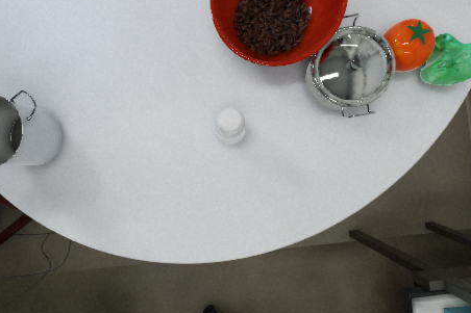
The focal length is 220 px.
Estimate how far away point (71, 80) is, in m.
0.340
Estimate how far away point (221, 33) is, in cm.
26.3
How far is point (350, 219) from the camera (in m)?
1.012
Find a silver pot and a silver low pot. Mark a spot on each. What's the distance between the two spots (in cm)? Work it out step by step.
Silver pot: at (25, 132), depth ≈ 28.0 cm
Silver low pot: at (322, 99), depth ≈ 28.7 cm
Gap across the image ≈ 39.0 cm
Depth gap = 28.7 − 28.0 = 0.7 cm
Total distance = √(gap across the image² + depth gap²) = √(39.0² + 0.7²) = 39.0 cm
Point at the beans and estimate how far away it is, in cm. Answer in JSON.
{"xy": [292, 6], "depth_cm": 29.9}
